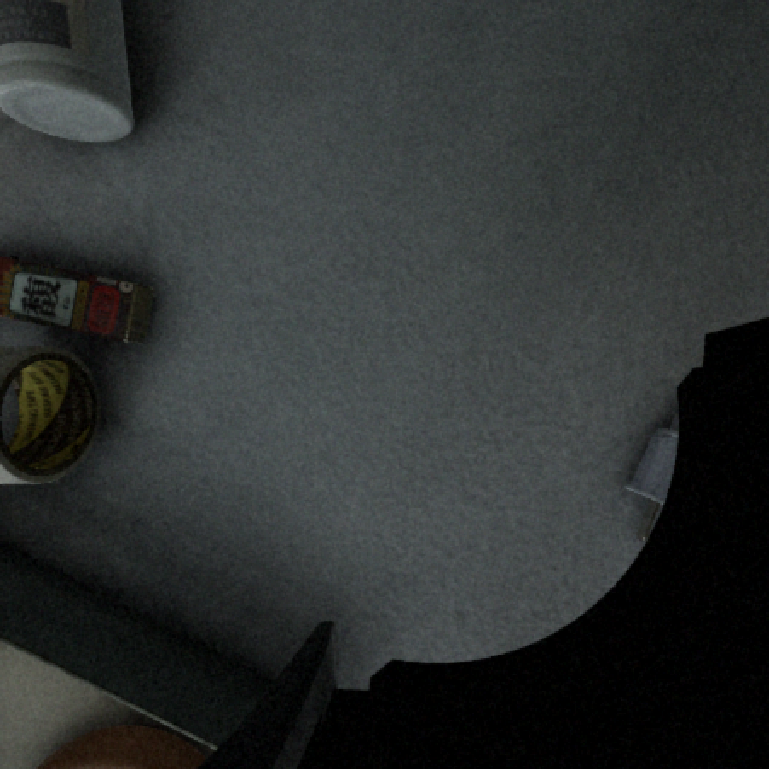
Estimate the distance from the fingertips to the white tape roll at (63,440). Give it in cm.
18.0 cm

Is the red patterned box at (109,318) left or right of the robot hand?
left

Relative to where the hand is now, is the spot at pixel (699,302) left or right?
right

